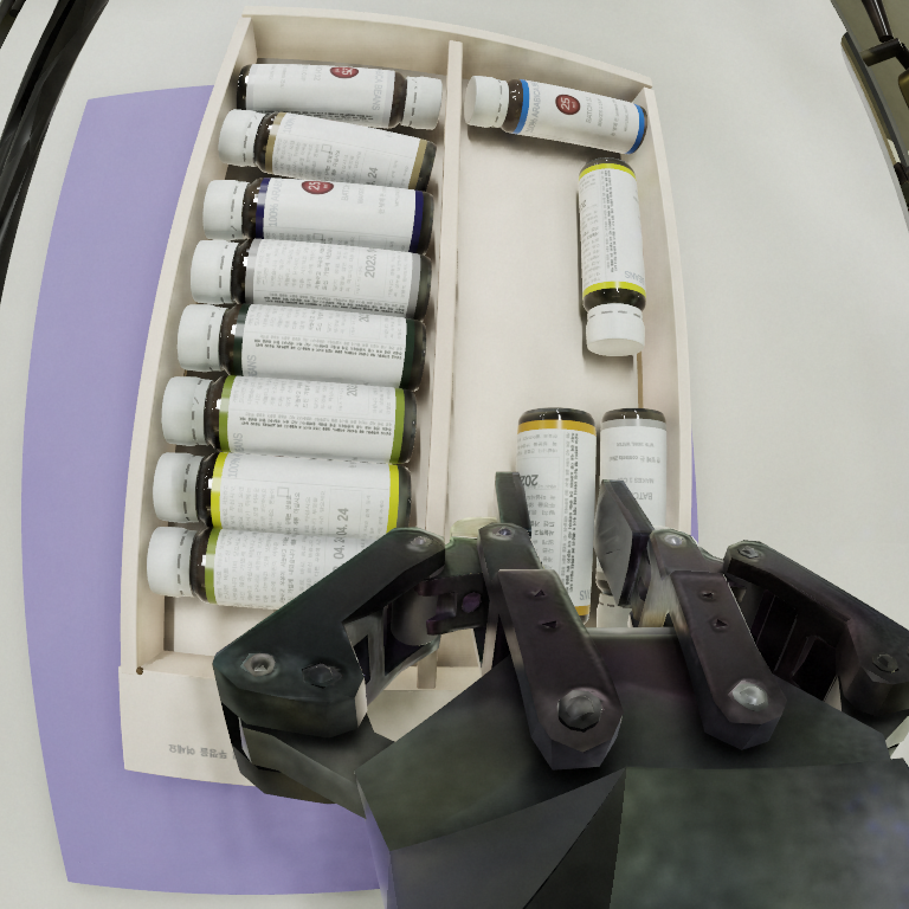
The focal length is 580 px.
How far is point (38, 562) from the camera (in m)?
0.169
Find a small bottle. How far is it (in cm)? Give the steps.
Pixel: (320, 504)
Edge pixels: (196, 488), (410, 504)
Span in the image = √((410 - 196)² + (504 - 488)²) = 215 px
Physical span ≈ 6.3 cm
Distance = focal length · physical span / span in the image = 580 · 6.3 / 215 = 17.0 cm
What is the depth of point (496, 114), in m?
0.199
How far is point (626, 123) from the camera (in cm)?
20.4
